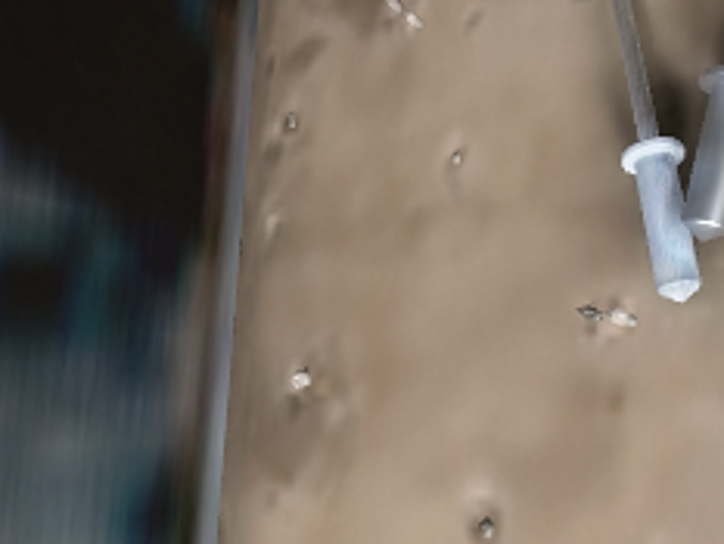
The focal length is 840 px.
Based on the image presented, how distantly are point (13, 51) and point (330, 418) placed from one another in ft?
0.153

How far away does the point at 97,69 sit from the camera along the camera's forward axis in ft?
0.319

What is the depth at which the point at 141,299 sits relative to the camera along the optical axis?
99mm

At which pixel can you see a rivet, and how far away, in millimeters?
(675, 237), 69 millimeters

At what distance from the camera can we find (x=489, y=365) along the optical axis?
0.280 feet

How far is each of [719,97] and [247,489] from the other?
0.069 metres

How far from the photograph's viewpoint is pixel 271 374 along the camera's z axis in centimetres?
10.4

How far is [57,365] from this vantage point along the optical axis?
92mm

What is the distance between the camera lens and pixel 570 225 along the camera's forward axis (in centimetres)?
8.2

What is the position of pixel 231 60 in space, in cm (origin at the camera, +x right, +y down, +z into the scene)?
(-1.4, -2.5, 11.0)

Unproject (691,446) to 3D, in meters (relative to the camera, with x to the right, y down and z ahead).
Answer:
(0.029, 0.016, 0.070)

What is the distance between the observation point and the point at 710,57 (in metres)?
0.074

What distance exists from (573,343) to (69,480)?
5.0cm

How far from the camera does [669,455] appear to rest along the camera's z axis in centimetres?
7.1
